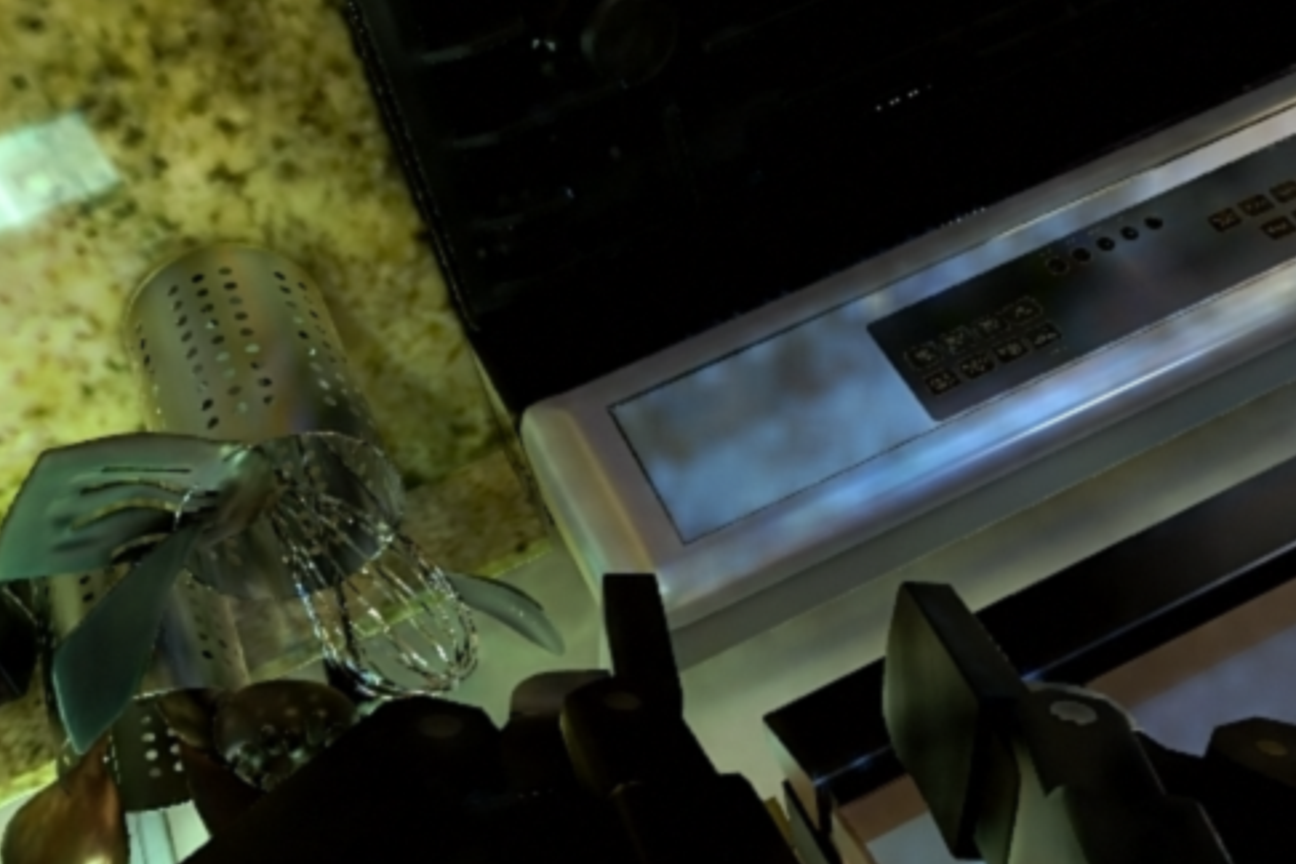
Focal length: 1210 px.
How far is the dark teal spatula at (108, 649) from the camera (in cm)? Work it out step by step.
Physical span: about 12.2 cm
Edges: (61, 721), (197, 517)
Span in the image = sqrt((197 - 61)^2 + (721 - 517)^2) = 245 px
Depth = focal length * physical span / span in the image = 1210 * 12.2 / 245 = 60.3 cm
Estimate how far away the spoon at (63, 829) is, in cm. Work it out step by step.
Physical span: about 7.2 cm
Edges: (0, 840), (124, 819)
Span in the image = sqrt((124 - 0)^2 + (840 - 819)^2) = 126 px
Depth = focal length * physical span / span in the image = 1210 * 7.2 / 126 = 69.1 cm
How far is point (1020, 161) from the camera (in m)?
0.849
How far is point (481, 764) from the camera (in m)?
0.115
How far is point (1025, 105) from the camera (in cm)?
88.5
